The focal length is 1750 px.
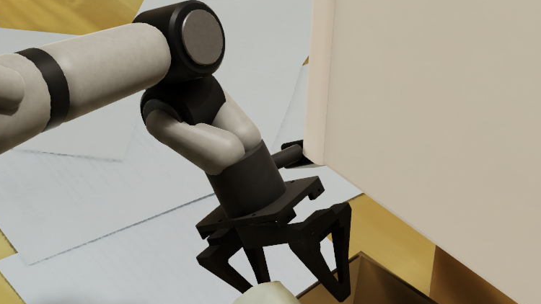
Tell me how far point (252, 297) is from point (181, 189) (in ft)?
1.27

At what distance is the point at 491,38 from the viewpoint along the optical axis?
1177mm

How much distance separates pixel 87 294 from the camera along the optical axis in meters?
1.67

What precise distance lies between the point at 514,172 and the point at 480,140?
1.36 inches

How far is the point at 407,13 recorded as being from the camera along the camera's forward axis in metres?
1.23

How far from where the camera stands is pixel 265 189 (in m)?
1.45

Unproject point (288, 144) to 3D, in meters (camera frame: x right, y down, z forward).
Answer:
(0.016, -0.007, 1.534)

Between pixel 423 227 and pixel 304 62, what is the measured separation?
67.2cm

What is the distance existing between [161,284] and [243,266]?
3.28 inches

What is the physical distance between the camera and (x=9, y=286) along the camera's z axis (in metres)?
1.68

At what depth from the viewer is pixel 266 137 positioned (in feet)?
6.10

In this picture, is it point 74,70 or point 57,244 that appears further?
point 57,244

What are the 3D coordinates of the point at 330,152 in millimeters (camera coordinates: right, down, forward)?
(47, 0, 1375)

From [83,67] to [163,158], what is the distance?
1.647 ft

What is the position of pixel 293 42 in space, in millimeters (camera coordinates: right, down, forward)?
(27, -125, 1996)

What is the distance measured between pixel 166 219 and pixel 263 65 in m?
0.28

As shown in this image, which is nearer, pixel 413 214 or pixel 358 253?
pixel 413 214

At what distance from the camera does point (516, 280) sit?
1267mm

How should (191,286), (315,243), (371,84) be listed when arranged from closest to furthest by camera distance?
(371,84) < (315,243) < (191,286)

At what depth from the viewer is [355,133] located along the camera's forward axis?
134.0 cm

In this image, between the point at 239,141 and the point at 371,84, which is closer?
the point at 371,84

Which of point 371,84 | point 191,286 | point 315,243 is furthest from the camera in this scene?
point 191,286

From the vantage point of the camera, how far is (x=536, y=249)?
1235mm
